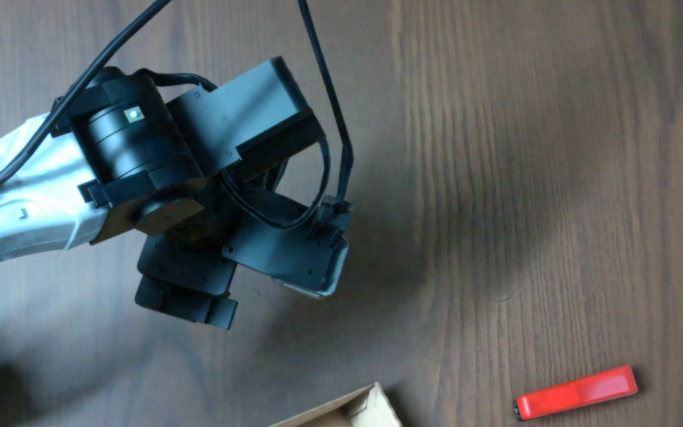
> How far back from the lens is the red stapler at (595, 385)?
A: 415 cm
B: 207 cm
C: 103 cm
C
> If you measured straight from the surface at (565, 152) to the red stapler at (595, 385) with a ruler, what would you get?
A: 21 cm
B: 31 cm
A
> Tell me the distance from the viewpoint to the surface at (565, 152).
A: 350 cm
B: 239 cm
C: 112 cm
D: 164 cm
C
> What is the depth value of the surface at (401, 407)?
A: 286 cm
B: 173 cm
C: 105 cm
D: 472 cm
C
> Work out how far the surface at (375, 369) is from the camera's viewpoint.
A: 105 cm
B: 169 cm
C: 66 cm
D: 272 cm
A
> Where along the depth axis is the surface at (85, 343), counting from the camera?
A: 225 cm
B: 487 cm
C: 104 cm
C
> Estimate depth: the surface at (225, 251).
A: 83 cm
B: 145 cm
A
